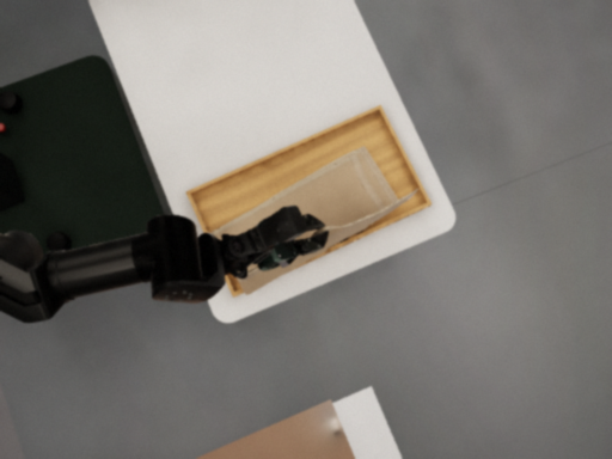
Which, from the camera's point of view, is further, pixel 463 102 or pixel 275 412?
pixel 463 102

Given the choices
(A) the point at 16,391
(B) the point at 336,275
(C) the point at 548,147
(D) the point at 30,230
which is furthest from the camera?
(C) the point at 548,147

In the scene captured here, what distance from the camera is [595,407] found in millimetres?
2142

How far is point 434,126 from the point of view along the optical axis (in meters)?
2.33

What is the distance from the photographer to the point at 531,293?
7.258 ft

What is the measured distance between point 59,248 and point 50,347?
0.47 m

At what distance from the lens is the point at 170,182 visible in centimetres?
145.3

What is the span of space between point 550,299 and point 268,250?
4.907 ft

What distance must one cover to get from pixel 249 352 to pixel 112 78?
3.257ft

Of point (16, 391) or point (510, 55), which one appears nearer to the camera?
point (16, 391)

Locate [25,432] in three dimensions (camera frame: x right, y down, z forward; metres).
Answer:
(-0.920, 0.665, 2.080)

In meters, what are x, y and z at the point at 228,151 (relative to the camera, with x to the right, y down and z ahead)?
(-0.178, -0.181, 1.468)

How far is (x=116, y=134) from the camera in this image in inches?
76.72

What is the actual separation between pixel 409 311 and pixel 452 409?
353mm

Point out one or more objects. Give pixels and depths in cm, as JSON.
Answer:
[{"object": "wooden tray", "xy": [326, 150], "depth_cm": 146.3}]

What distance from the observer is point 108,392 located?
211.1cm

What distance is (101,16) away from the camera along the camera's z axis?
5.004 feet

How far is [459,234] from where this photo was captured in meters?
2.25
